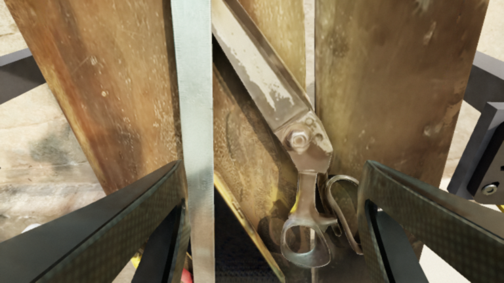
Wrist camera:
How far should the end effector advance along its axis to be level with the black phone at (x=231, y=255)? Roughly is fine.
approximately 11cm
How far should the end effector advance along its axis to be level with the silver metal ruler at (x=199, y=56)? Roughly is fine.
approximately 11cm
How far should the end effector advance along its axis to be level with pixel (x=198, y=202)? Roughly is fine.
approximately 11cm
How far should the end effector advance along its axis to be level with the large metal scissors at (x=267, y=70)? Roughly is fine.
approximately 11cm
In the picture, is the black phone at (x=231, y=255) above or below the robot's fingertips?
below
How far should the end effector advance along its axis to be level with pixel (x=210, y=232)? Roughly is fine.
approximately 11cm
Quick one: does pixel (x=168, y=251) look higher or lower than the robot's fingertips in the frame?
lower
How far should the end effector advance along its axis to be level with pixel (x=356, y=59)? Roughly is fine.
approximately 11cm
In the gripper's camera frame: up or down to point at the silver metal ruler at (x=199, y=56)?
up
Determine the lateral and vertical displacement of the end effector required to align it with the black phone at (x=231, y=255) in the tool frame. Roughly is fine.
left by 3cm, down by 19cm
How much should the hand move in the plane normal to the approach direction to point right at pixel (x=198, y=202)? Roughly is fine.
left by 5cm, down by 12cm
